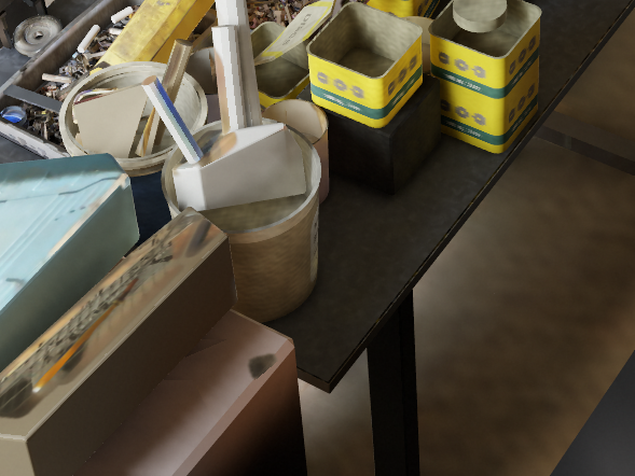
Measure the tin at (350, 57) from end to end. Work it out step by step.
True size: about 17.3 cm
Endpoints: (310, 42), (420, 85)
Size in the image = sqrt((420 - 310)^2 + (85 - 42)^2) = 118 px
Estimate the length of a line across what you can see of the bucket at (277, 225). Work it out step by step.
True size: about 20.1 cm
Endpoints: (161, 186), (296, 129)
Size in the image = sqrt((296 - 161)^2 + (186 - 129)^2) = 147 px
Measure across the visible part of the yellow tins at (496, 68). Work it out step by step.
True size: about 16.3 cm
Endpoints: (430, 66), (538, 70)
Size in the image = sqrt((538 - 430)^2 + (70 - 66)^2) = 108 px
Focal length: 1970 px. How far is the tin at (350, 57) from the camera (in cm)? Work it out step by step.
Distance = focal length * true size / size in the image = 1970 * 17.3 / 118 = 288.8 cm
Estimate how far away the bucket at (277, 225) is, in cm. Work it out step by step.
Distance = focal length * true size / size in the image = 1970 * 20.1 / 147 = 269.4 cm
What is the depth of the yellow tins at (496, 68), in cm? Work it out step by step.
Distance = focal length * true size / size in the image = 1970 * 16.3 / 108 = 297.3 cm
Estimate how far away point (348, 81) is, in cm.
272.3
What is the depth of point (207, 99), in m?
2.803
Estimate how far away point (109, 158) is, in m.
2.557
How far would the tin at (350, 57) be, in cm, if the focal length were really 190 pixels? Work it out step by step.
Distance = focal length * true size / size in the image = 190 * 17.3 / 118 = 27.9 cm
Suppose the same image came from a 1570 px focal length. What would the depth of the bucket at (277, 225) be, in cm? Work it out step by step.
Distance = focal length * true size / size in the image = 1570 * 20.1 / 147 = 214.7 cm
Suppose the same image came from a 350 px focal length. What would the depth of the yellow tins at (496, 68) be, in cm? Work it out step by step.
Distance = focal length * true size / size in the image = 350 * 16.3 / 108 = 52.8 cm
